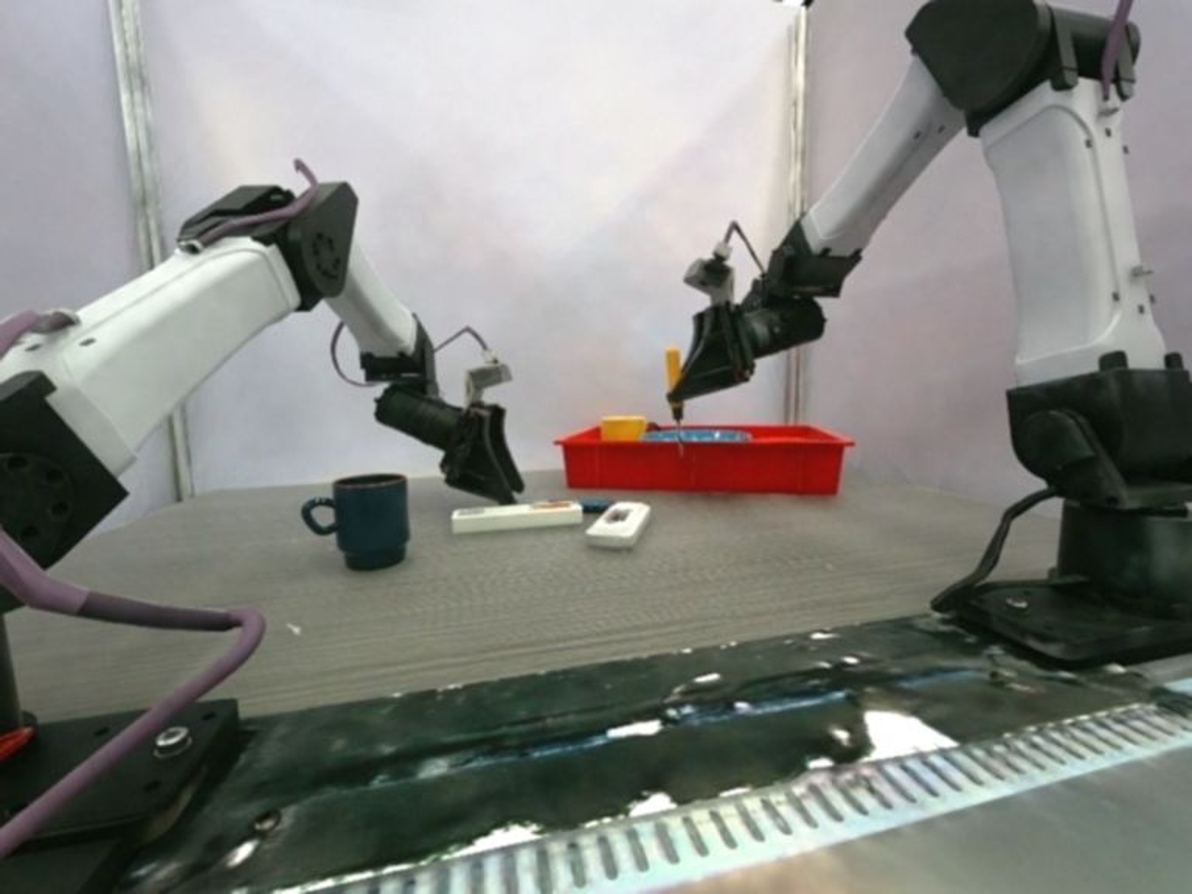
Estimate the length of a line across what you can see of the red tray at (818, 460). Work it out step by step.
Actual span: about 40.7 cm
Endpoints: (563, 460), (842, 460)
Span in pixels = 842 - 563 = 279 px
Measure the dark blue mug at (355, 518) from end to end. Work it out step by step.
Actual span: about 9.2 cm
Endpoints: (353, 476), (359, 570)
Span in pixels = sqrt((359 - 353)^2 + (570 - 476)^2) = 94 px
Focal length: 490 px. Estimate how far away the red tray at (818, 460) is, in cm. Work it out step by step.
Distance = focal length * actual span / span in pixels = 490 * 40.7 / 279 = 71.5 cm
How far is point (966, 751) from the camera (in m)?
0.221
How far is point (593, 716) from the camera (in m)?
0.243
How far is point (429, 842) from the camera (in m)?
0.177
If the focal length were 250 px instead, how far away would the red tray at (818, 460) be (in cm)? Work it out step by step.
Distance = focal length * actual span / span in pixels = 250 * 40.7 / 279 = 36.5 cm
